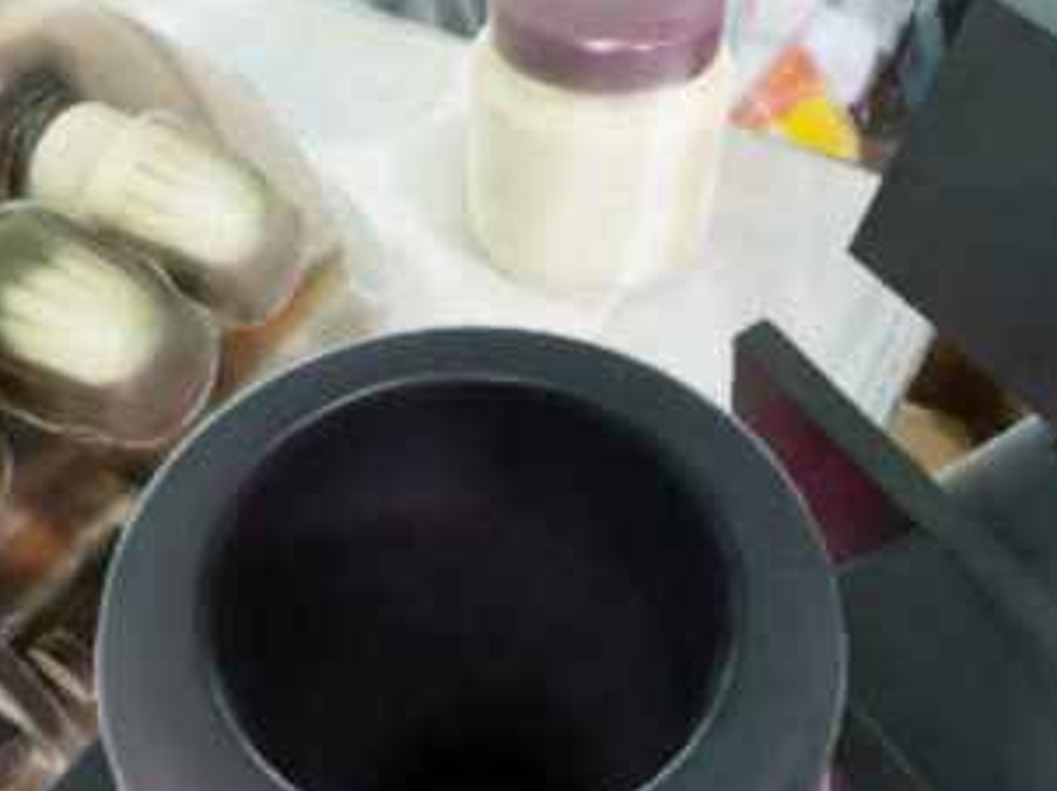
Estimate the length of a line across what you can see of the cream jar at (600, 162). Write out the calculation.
Real size ≈ 8.7 cm
Edges: (472, 155), (717, 170)
Size in pixels = √((717 - 472)² + (170 - 155)²) = 245 px
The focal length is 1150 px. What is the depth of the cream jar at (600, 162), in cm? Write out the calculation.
Distance = focal length · real size / size in pixels = 1150 · 8.7 / 245 = 40.8 cm
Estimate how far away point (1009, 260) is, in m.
0.089
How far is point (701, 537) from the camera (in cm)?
7.3
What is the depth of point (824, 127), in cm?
104.3
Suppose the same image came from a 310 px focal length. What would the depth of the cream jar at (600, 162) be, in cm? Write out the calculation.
Distance = focal length · real size / size in pixels = 310 · 8.7 / 245 = 11.0 cm
